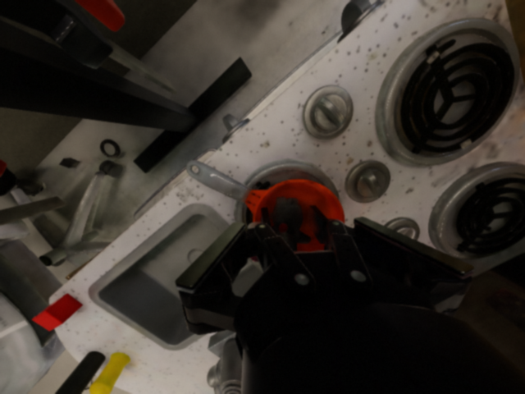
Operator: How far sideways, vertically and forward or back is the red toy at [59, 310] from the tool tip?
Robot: left: 12.5 inches, down: 6.2 inches and forward: 0.8 inches
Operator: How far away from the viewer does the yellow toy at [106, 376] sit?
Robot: 10.6 inches
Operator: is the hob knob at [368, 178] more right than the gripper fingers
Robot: yes
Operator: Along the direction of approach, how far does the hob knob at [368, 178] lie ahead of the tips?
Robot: 0.7 inches
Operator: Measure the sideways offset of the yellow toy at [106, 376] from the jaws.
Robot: left: 11.1 inches
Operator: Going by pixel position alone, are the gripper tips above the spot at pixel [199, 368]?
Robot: yes
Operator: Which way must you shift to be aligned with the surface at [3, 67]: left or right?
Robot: left
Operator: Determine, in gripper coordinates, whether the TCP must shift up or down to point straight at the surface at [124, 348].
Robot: down
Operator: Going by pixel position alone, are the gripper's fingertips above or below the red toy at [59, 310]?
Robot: above
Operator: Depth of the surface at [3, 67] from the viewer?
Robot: 6.7 inches
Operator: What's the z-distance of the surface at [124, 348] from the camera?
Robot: 11.6 inches
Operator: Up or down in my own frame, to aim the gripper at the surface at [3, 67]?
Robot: up
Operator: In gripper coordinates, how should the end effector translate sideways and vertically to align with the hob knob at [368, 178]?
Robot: right: 3.6 inches and up: 1.3 inches
